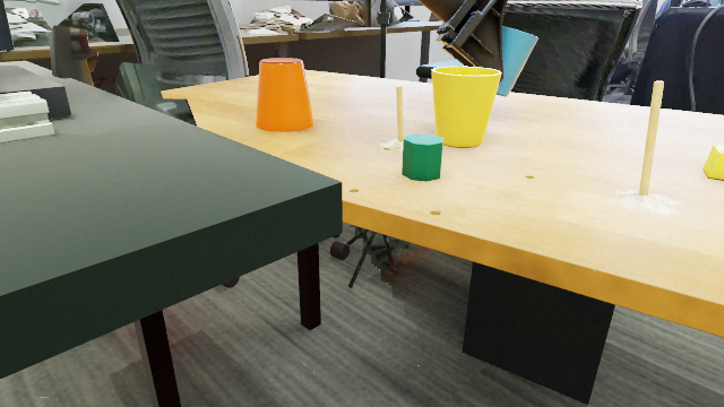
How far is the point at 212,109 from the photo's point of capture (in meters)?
0.72

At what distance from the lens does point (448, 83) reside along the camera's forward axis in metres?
0.51

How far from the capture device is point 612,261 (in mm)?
307

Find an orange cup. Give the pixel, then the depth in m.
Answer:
[274,98], 0.582 m

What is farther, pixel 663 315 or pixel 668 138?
pixel 668 138

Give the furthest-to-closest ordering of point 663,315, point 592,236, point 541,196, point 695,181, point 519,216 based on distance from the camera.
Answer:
point 695,181 > point 541,196 > point 519,216 > point 592,236 > point 663,315

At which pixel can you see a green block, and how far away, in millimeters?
[428, 163], 431 millimeters

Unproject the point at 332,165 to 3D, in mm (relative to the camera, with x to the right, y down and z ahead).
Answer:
(-31, -39, 478)

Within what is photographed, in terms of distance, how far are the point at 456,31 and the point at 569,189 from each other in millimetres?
288

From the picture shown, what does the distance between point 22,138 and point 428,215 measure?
0.882 feet

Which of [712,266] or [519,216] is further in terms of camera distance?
[519,216]

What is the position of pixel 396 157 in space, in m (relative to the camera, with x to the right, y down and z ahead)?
(0.037, -0.049, 0.504)

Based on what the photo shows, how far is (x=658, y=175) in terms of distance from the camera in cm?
46.0

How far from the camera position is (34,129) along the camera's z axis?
26.4cm

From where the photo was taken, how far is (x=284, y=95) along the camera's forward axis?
0.58 m

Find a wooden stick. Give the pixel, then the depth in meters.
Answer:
[651,138], 0.378 meters

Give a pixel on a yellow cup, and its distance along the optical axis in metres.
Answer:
(458,94), 0.505 metres

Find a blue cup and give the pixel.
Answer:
(514, 53)

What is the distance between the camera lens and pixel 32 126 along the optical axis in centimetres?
26.3

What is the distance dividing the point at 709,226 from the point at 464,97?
251 mm

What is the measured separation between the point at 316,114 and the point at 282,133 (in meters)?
0.11

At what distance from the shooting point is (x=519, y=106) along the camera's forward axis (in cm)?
75.3
